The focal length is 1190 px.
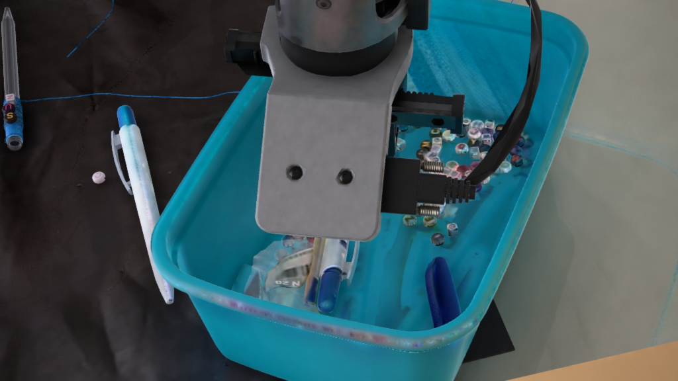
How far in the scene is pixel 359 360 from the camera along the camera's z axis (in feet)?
1.591

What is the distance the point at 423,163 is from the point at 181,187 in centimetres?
11.2

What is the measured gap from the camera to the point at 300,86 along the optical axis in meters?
0.478

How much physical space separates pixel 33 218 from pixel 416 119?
22.5 centimetres

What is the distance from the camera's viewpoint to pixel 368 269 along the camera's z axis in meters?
0.565

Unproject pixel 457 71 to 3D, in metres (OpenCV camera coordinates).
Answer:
(0.061, -0.062, 0.619)

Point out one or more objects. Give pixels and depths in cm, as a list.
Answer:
- clear pen (10, 70): 68.7 cm
- wooden stick (314, 276): 55.4 cm
- blue pen cap (440, 274): 54.6 cm
- white pen (132, 159): 62.2 cm

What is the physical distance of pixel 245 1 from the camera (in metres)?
0.728

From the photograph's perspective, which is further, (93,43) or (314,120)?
(93,43)

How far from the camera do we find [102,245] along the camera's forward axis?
0.600m

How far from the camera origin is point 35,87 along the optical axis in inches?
27.19

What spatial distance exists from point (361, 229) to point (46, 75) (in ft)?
1.000

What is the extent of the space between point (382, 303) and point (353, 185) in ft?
0.329

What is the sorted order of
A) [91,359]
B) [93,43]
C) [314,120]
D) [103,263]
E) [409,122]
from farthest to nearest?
[93,43]
[103,263]
[91,359]
[409,122]
[314,120]

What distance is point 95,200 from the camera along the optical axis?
2.042 feet

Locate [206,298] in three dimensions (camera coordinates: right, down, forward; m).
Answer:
(-0.053, 0.044, 0.478)

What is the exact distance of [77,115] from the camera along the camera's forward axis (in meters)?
0.669
